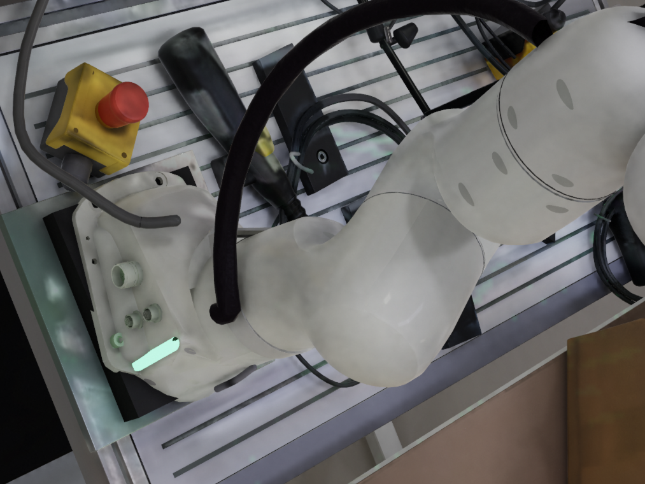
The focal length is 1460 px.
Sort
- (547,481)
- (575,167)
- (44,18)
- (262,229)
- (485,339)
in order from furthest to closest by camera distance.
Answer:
1. (485,339)
2. (547,481)
3. (44,18)
4. (262,229)
5. (575,167)

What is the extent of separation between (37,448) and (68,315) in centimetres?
60.6

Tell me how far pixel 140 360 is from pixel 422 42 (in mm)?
632

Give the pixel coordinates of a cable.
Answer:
[32,153]

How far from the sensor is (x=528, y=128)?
950 mm

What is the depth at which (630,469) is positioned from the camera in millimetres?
1468

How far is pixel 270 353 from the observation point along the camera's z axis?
1261 millimetres

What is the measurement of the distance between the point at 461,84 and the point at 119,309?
2.105ft

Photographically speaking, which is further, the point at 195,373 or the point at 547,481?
the point at 547,481

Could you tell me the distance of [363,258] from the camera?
1076 mm

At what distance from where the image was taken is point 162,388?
4.437 feet

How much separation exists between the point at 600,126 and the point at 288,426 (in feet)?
2.20

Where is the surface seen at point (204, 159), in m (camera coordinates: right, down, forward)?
(-0.121, -0.085, 1.501)

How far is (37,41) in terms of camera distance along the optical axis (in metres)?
1.40

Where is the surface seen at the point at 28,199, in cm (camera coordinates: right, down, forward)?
(-27.2, -4.0, 135.1)

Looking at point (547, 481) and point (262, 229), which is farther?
point (547, 481)

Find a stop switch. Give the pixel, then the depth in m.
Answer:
[93, 97], 1.356 m

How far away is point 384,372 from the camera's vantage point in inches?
42.27

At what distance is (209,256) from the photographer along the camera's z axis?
1299mm
